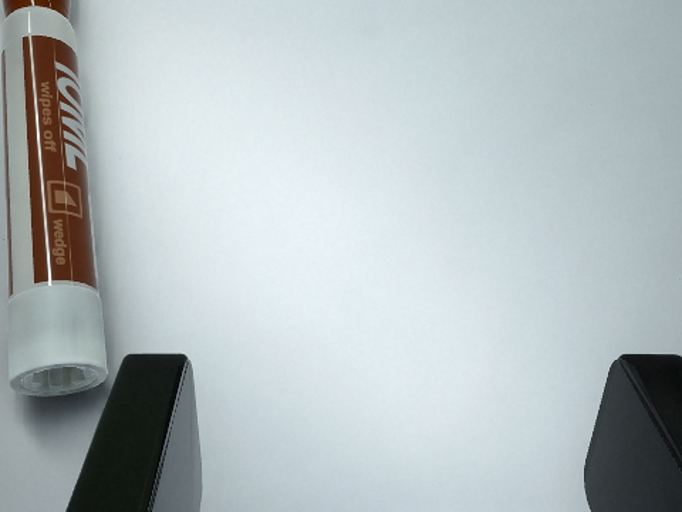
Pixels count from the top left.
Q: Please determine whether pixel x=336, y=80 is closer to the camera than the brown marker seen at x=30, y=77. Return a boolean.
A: false
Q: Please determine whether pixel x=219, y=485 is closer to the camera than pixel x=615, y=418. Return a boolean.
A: false
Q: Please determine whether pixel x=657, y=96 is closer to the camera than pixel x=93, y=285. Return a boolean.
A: false
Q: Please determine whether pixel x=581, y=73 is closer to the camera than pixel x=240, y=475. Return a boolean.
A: false
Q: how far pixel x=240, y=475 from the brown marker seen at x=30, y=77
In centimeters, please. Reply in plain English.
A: Measured point to point, pixel x=240, y=475 and the brown marker seen at x=30, y=77 are 9.9 cm apart.
